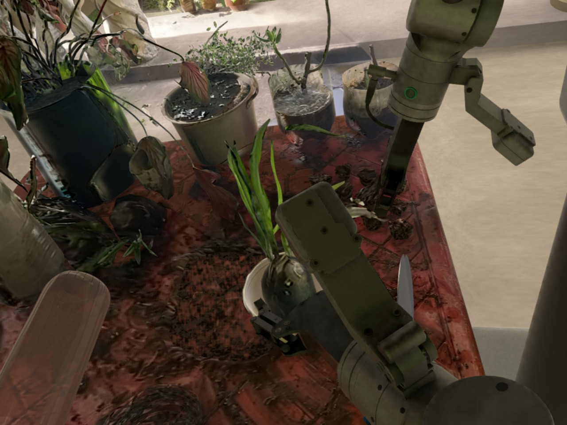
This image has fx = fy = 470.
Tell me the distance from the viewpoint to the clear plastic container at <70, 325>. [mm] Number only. 568
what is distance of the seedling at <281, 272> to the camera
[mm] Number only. 515
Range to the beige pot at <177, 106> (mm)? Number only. 852
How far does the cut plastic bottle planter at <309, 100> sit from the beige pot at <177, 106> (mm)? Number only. 245
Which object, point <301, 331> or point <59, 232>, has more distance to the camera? point <59, 232>
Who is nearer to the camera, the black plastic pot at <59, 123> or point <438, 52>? point <438, 52>
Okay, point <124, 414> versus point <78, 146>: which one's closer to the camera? point <124, 414>
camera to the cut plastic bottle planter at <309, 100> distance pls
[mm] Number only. 781
